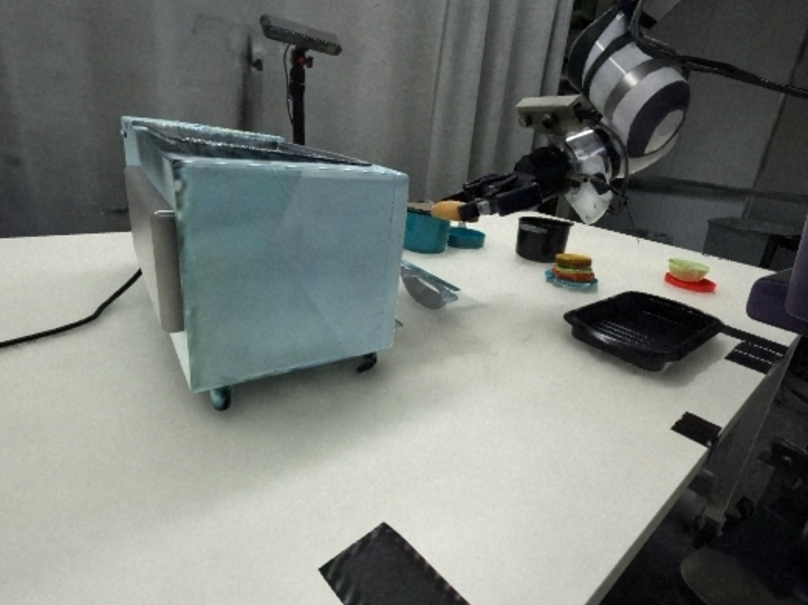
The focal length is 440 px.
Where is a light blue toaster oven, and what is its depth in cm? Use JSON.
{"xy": [282, 290], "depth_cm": 35.7}
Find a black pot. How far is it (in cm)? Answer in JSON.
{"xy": [531, 243], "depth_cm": 94.0}
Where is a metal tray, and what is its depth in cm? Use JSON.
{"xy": [209, 147], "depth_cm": 31.7}
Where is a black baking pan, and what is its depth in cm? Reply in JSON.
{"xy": [652, 331], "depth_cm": 64.8}
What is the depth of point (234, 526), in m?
0.270
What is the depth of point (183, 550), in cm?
25.3
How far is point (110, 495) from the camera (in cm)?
28.0
